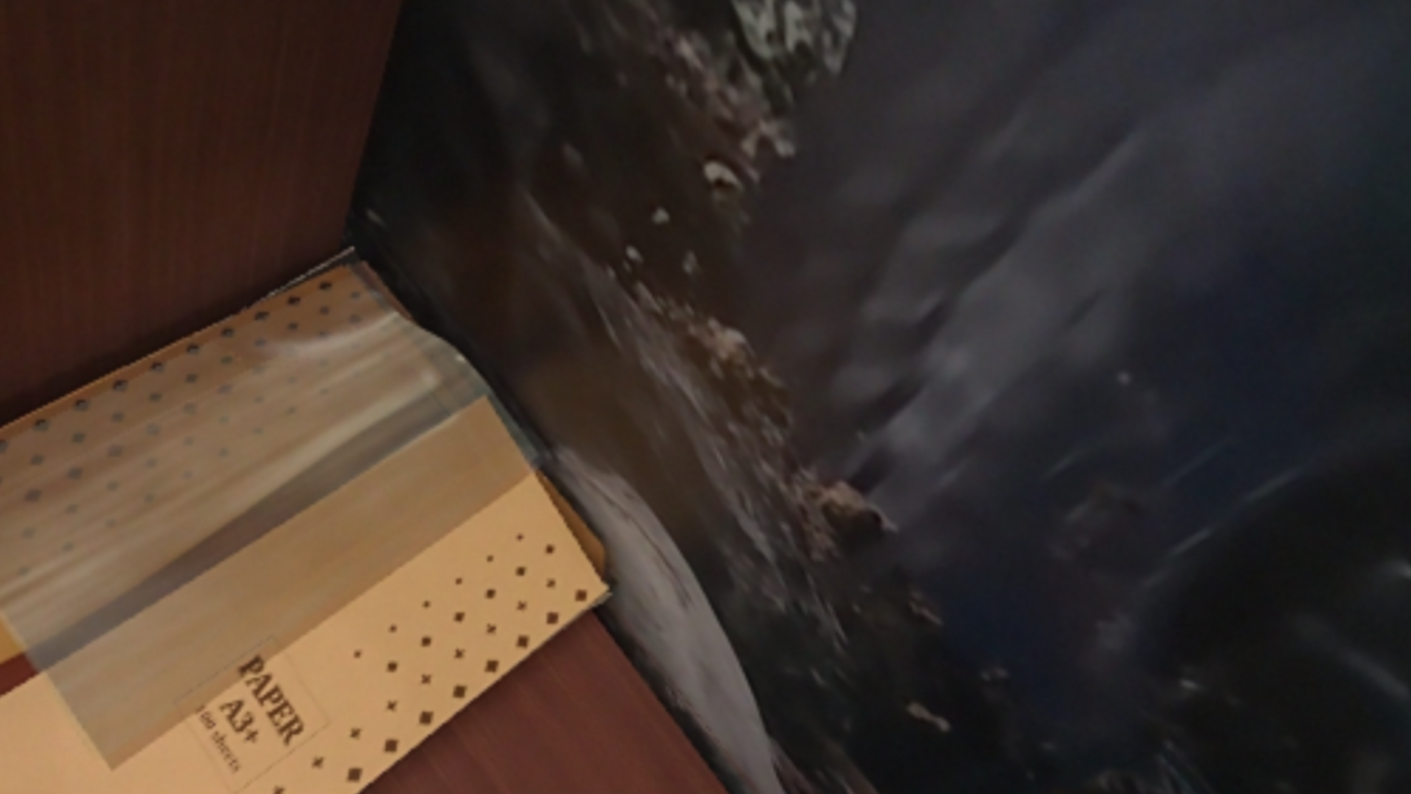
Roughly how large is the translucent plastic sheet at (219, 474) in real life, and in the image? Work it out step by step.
Real span ≈ 33.8 cm
Edge pixels: (5, 626), (424, 330)
Span in pixels = √((424 − 5)² + (626 − 330)²) = 513 px
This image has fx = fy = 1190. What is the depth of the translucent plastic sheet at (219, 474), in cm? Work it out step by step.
Distance = focal length × real span / span in pixels = 1190 × 33.8 / 513 = 78.4 cm
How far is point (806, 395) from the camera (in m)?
0.642
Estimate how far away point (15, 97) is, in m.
0.613
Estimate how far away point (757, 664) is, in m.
0.793
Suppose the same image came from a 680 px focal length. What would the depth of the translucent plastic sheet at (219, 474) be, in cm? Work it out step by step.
Distance = focal length × real span / span in pixels = 680 × 33.8 / 513 = 44.8 cm
